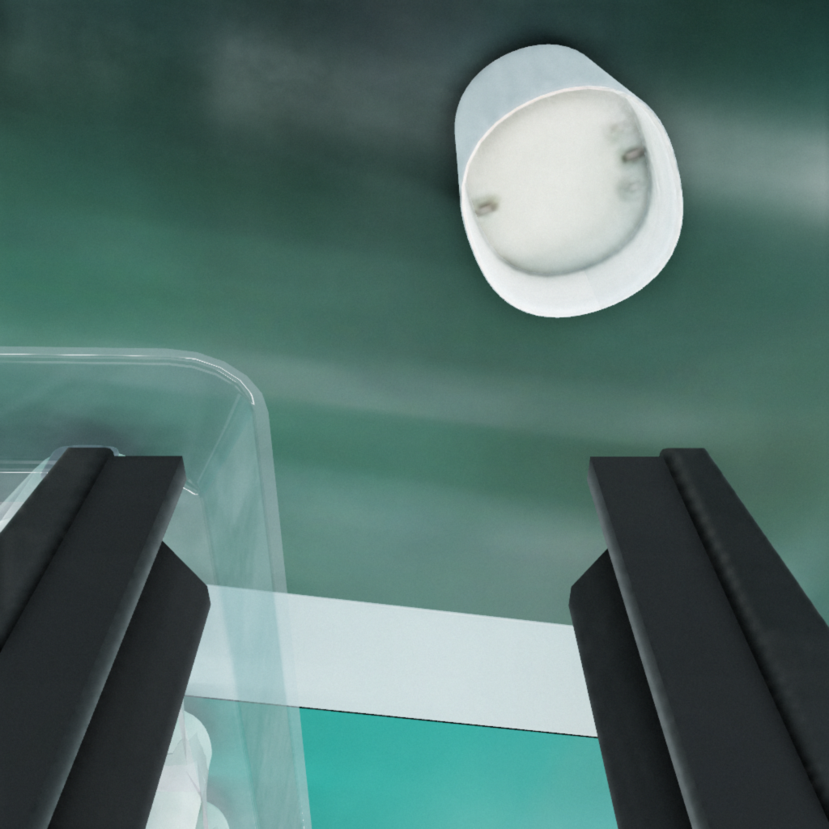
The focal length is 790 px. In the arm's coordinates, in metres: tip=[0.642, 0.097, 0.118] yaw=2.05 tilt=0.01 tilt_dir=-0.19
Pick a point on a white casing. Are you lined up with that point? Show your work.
White casing: pixel (575, 184)
Spot straight below the gripper: (400, 284)
Error right in the image: about 0.025 m
Error up in the image: about 0.026 m
Image right, in the arm's axes = (cos(yaw), sin(yaw)) = (cos(2.05), sin(2.05)) = (-0.461, 0.887)
Image up, in the arm's axes = (-sin(yaw), cos(yaw)) = (-0.887, -0.461)
Move = error right * image right + error up * image up = 0.025 * (-0.461, 0.887) + 0.026 * (-0.887, -0.461) = (-0.035, 0.010) m
New position = tip + move = (0.642, 0.097) + (-0.035, 0.010) = (0.607, 0.107) m
Distance to move = sqrt((-0.035)^2 + 0.010^2) = 0.036 m
Lined up (within 0.02 m)? 0.036 >= 0.02, so no
